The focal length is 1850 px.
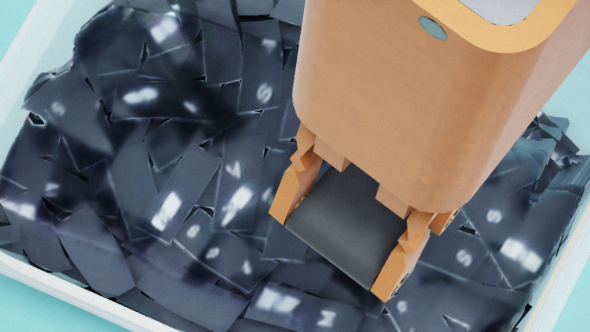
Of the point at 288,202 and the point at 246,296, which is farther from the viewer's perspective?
the point at 246,296

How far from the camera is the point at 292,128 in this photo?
53.9 centimetres

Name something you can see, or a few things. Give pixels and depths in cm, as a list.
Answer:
- black labels (188, 106): 54.6 cm

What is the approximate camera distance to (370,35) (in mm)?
286

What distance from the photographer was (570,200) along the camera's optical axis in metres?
0.529

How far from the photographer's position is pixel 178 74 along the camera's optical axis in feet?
1.815

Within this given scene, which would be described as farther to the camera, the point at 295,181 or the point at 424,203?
the point at 295,181

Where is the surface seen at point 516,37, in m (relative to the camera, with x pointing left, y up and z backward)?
(-0.032, 0.018, -0.264)

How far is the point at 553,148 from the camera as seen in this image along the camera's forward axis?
54.3cm

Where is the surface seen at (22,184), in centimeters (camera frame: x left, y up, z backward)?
(7.9, -0.5, -53.5)

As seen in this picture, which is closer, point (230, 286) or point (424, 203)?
point (424, 203)

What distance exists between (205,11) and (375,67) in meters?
0.269

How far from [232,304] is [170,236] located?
27 mm

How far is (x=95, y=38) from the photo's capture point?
555 millimetres

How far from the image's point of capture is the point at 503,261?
0.525 metres

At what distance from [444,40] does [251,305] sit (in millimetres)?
259

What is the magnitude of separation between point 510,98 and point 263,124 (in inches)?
10.20

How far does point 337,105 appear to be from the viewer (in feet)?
1.054
